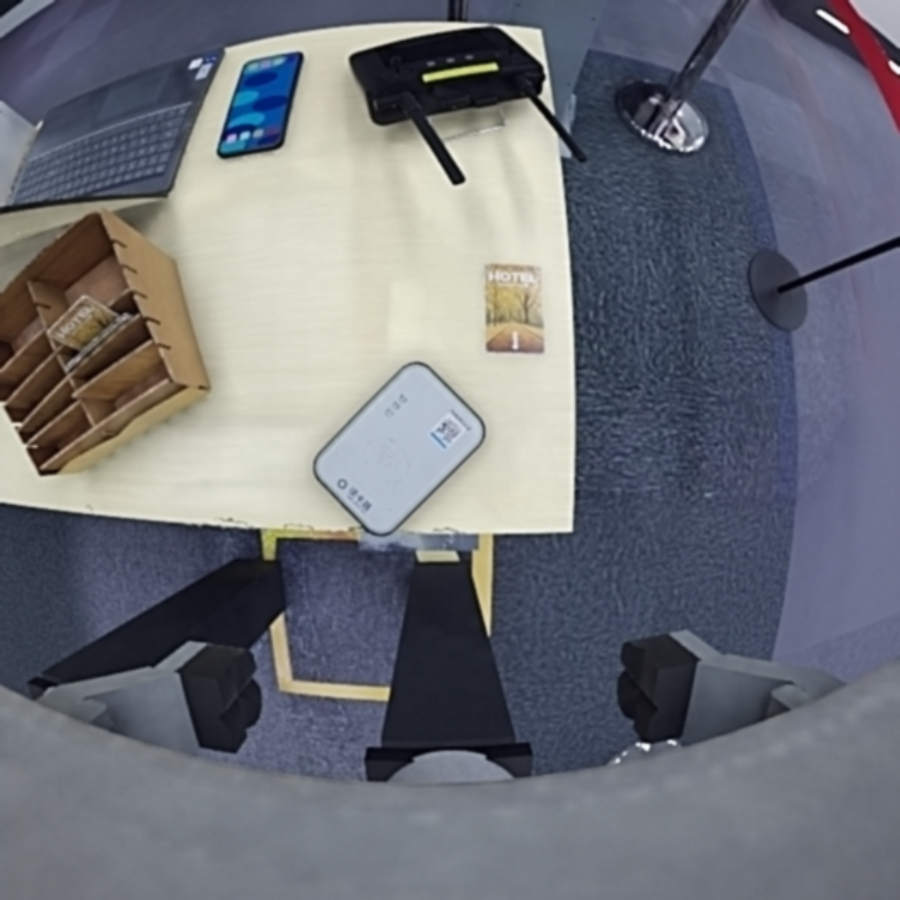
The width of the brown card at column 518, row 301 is 55 mm.
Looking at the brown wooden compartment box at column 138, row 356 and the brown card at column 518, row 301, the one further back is the brown card.
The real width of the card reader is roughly 90 mm.
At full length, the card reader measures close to 133 mm.
